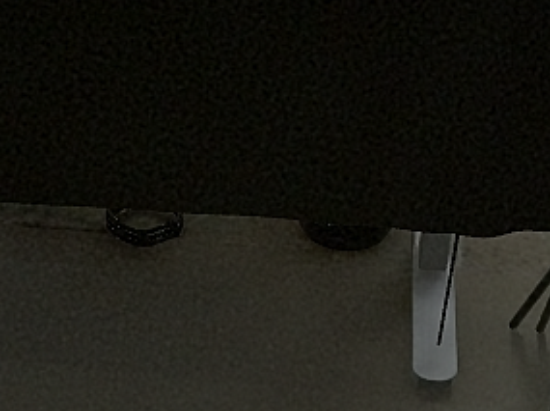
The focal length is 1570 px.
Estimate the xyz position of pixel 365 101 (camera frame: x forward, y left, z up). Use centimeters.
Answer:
(214.1, -12.3, 14.2)

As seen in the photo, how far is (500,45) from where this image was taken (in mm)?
2069

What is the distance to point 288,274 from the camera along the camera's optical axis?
2755 millimetres

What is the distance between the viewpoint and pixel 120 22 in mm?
2111

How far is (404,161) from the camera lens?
7.215 feet

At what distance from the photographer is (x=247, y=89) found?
2.155 metres

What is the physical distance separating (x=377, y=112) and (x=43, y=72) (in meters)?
0.463

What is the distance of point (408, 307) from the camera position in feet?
8.848

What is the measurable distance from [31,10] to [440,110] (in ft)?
1.871

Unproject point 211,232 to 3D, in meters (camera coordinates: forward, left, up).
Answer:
(2.842, 0.115, -0.049)

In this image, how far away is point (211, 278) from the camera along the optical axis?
8.985ft

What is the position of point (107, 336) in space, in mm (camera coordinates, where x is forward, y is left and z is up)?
(2610, 279, -218)

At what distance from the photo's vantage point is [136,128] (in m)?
2.206

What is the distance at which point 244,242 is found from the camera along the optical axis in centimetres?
282.3
